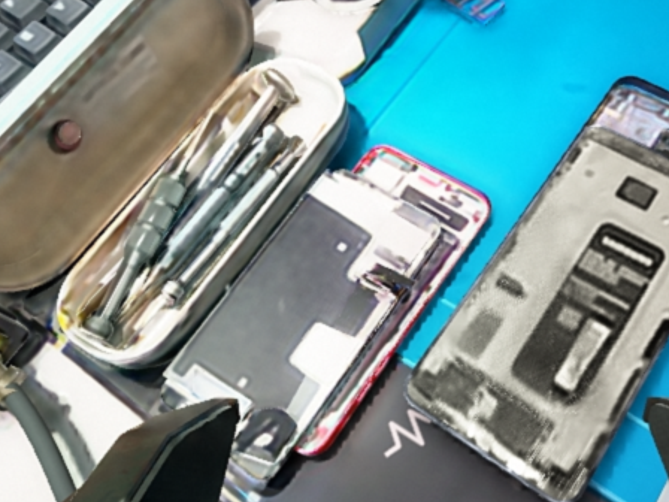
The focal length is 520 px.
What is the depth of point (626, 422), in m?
0.20
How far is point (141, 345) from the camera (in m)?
0.22
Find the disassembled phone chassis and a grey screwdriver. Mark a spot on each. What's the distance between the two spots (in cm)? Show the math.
Disassembled phone chassis: pixel (641, 263), depth ≈ 21.4 cm
Grey screwdriver: pixel (135, 257), depth ≈ 21.6 cm
Offset across the image ≈ 21.0 cm
Depth offset = 21.6 − 21.4 = 0.2 cm
Straight-line distance = √(offset across the image² + depth offset²) = √(21.0² + 0.2²) = 21.0 cm
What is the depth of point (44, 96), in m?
0.19
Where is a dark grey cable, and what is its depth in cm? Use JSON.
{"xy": [39, 426], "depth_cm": 19.4}
